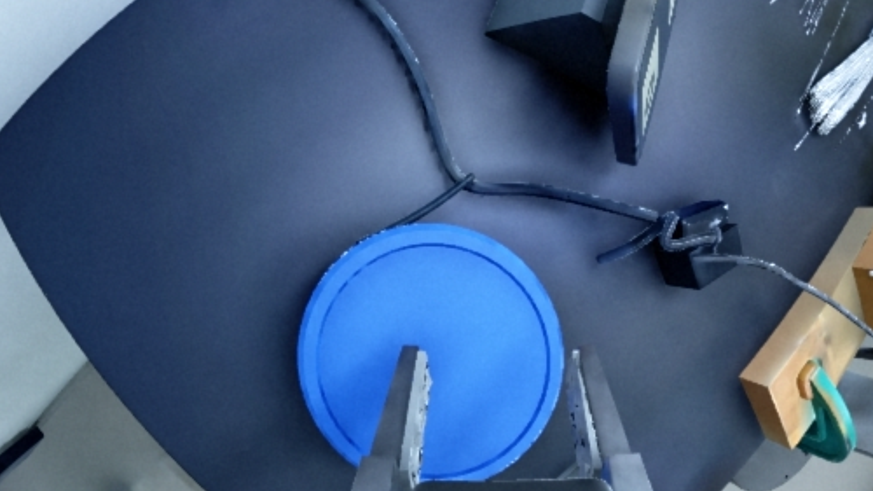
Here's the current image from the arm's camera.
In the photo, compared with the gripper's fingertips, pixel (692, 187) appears higher.
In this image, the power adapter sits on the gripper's right.
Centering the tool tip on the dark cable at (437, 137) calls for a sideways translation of 2.3cm to the left.
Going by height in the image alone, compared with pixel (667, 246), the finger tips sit lower.
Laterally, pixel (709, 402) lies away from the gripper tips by 12.4cm to the right.
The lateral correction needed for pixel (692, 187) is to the right.
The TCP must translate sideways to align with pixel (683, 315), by 9.8cm to the right.
